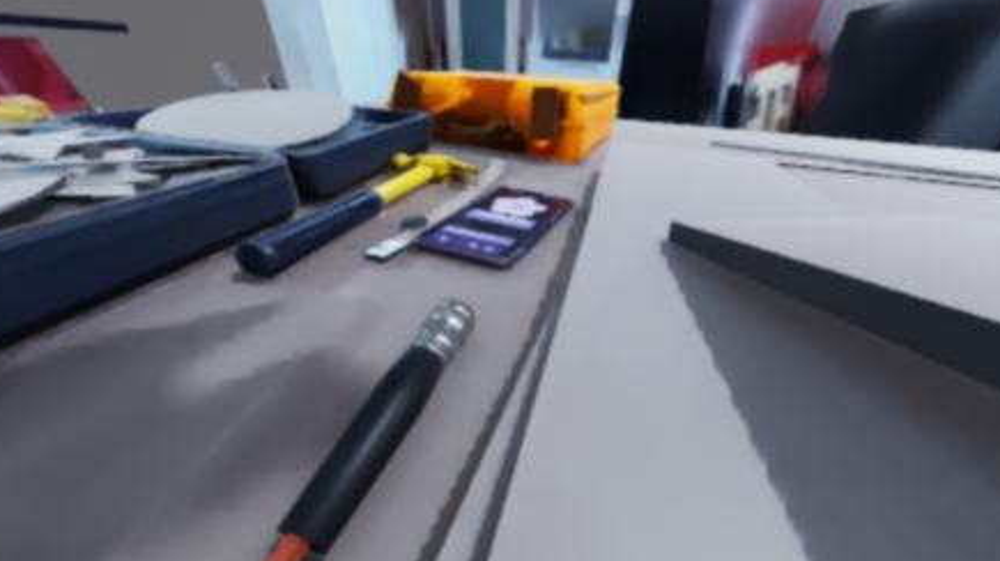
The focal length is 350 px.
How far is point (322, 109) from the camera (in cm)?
46.9
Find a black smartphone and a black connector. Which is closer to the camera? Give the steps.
Black smartphone: at (502, 231), depth ~ 28.6 cm
Black connector: at (357, 463), depth ~ 11.0 cm
Comparison: 11.0 < 28.6
Closer: black connector
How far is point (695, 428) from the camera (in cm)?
10.1
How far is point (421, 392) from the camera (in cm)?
13.8
